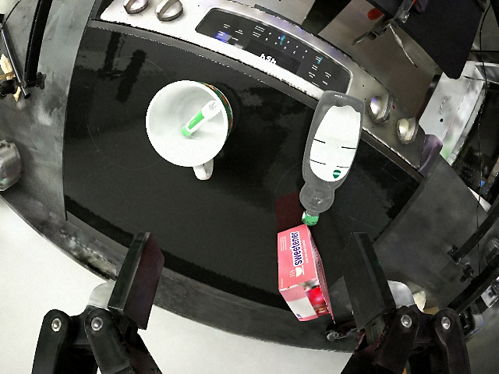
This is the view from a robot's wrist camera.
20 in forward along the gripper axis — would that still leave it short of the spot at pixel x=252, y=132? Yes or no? no
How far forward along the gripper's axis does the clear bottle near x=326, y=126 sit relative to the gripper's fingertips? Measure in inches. About 8.8 in.
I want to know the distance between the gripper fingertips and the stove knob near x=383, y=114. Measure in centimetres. It measures 33.8 cm.
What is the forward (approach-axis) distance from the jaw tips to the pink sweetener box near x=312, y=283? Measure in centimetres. It's 8.7 cm.
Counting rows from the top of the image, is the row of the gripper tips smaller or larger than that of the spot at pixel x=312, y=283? The row number is smaller for the gripper tips.
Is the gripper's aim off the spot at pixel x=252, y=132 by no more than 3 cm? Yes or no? no
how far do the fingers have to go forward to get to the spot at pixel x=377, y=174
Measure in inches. Roughly 9.7 in ahead of the tips.
